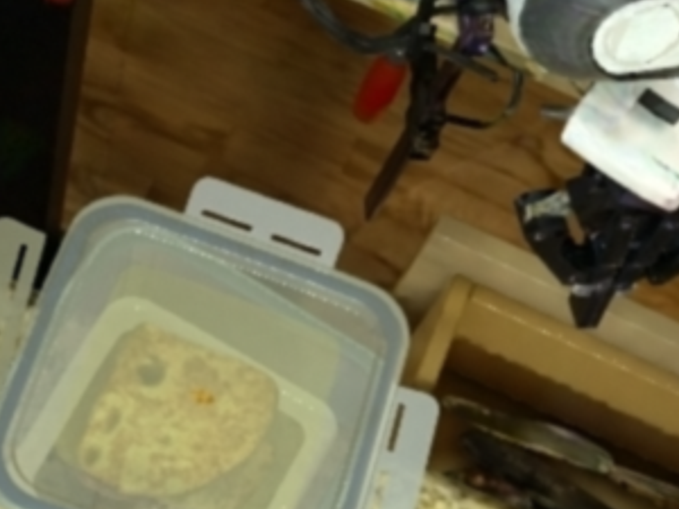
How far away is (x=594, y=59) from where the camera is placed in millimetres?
674

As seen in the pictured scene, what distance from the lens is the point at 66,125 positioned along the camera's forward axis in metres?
1.464

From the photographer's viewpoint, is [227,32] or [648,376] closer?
[648,376]

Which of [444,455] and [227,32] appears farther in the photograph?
[227,32]

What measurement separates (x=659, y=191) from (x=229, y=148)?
1258 mm

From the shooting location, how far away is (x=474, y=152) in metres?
2.036

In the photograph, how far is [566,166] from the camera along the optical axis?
2.060 meters

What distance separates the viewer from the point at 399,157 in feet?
3.695

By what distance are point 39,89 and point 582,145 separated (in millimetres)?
734

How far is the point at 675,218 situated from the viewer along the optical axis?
2.793ft

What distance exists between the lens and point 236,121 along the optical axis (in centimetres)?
197.6

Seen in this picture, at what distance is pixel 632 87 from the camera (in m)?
0.749

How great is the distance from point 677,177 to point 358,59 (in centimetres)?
134.8

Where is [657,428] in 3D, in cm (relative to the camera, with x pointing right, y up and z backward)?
(20.2, -11.1, -103.3)

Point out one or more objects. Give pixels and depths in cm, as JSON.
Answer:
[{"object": "serving spoon", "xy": [564, 498], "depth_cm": 102.3}]

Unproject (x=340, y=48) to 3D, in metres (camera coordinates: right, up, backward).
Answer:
(0.001, 0.259, -2.057)

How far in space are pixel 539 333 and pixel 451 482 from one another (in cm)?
16.7
